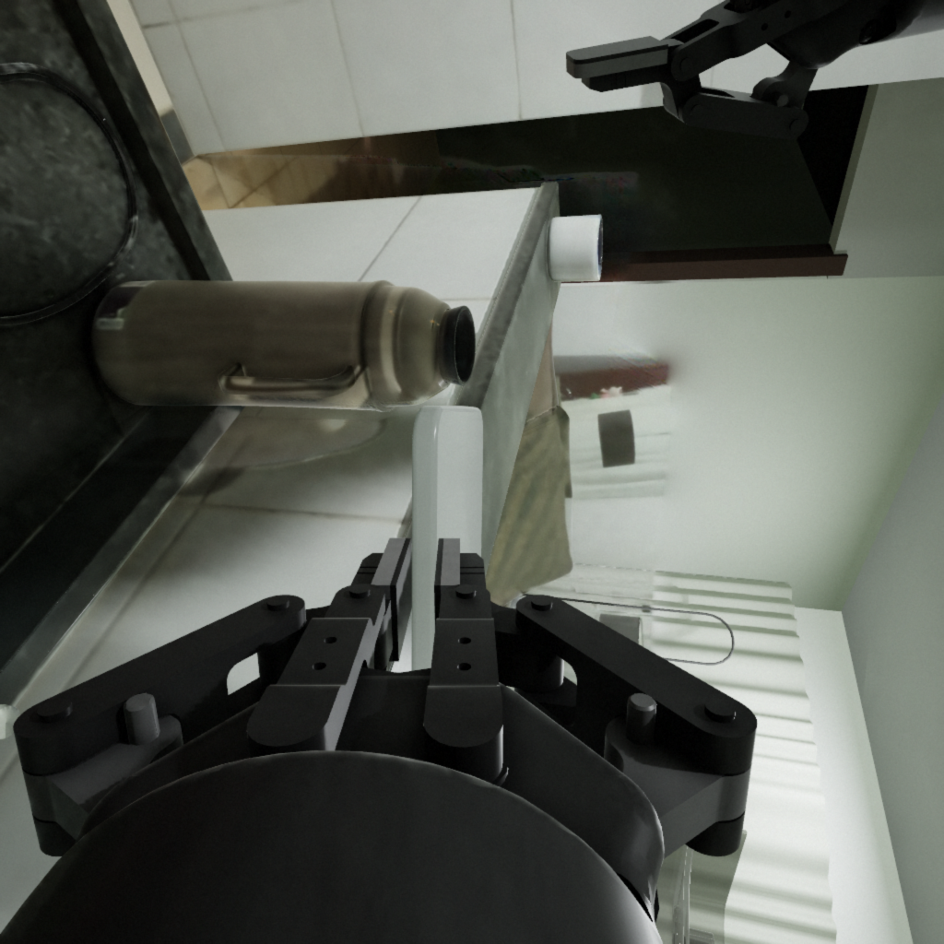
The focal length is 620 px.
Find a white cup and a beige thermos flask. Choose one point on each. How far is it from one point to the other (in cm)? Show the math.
White cup: pixel (581, 247), depth ≈ 77.8 cm
Beige thermos flask: pixel (348, 335), depth ≈ 42.9 cm
Offset in the image plane ≈ 29.2 cm
Depth offset = 77.8 - 42.9 = 34.9 cm
Distance = sqrt(offset in the image plane^2 + depth offset^2) = sqrt(29.2^2 + 34.9^2) = 45.5 cm
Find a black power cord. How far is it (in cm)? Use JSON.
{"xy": [118, 262], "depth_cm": 50.9}
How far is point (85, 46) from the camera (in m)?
0.47
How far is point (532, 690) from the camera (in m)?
0.14
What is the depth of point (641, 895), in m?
0.08
